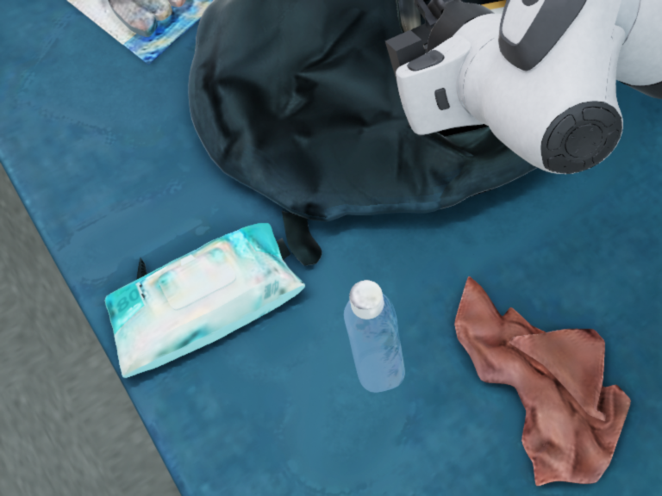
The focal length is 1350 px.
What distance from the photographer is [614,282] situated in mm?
1423

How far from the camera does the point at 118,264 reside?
1.496 meters

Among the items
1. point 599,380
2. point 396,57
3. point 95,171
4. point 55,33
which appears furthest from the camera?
point 55,33

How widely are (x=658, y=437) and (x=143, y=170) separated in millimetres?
644

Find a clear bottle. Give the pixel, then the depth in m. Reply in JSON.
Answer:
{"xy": [363, 334], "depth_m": 1.267}

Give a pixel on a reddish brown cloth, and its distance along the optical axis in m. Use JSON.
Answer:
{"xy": [533, 359], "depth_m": 1.384}

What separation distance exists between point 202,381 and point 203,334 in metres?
0.050

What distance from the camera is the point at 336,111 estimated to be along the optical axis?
1.469 metres

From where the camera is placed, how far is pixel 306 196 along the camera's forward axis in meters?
1.465

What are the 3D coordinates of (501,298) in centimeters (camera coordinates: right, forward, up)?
(18.0, 142.8, -5.3)

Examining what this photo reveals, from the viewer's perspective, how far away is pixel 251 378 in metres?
1.416

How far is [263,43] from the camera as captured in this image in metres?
1.519

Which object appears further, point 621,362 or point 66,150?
point 66,150

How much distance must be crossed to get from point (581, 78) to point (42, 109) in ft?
2.545

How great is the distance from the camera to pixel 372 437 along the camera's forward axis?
4.500ft

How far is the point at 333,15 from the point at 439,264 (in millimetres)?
313

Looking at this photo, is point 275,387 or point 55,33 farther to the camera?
point 55,33

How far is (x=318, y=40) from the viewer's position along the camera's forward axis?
1513 mm

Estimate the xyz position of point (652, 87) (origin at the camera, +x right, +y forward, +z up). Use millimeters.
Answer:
(268, 1121, 134)
